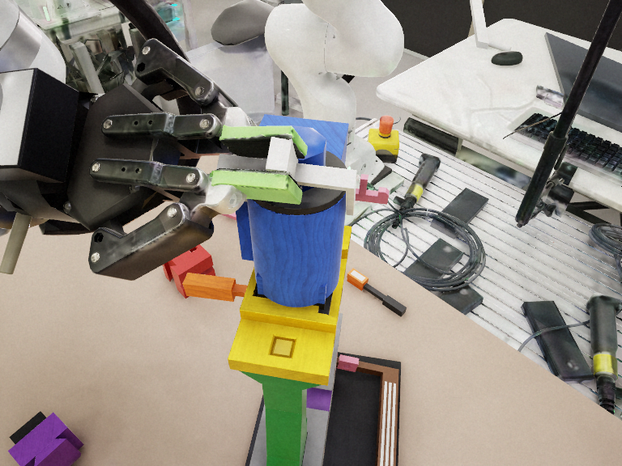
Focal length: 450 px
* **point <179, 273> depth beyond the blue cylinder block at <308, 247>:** 0.37m
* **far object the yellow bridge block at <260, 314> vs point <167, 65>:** the yellow bridge block at <260, 314>
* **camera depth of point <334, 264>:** 0.30m
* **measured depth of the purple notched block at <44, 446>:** 0.48m
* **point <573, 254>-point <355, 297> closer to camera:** point <355, 297>
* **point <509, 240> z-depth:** 0.98m
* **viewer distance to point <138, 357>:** 0.61m
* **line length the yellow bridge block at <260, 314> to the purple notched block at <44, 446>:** 0.34m
